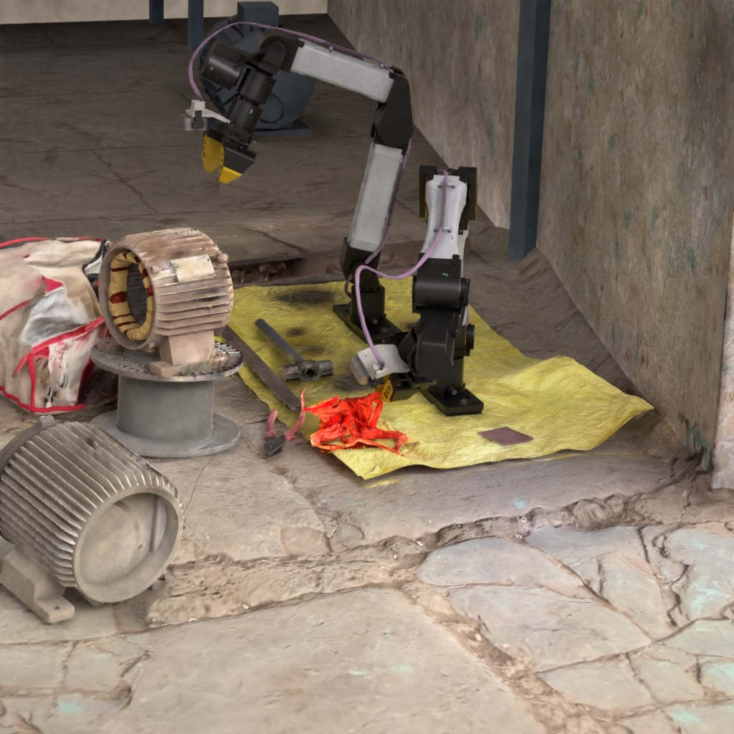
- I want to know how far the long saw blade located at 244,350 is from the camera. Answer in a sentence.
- The camera is separated from the long saw blade located at 244,350 by 4.65 meters.
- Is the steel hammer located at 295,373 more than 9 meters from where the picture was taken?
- No.
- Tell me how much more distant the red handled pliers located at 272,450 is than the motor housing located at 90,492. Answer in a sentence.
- The red handled pliers located at 272,450 sits deeper in the scene than the motor housing located at 90,492, by 0.68 meters.
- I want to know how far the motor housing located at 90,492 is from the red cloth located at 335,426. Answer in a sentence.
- The distance from the motor housing located at 90,492 to the red cloth located at 335,426 is 0.76 meters.
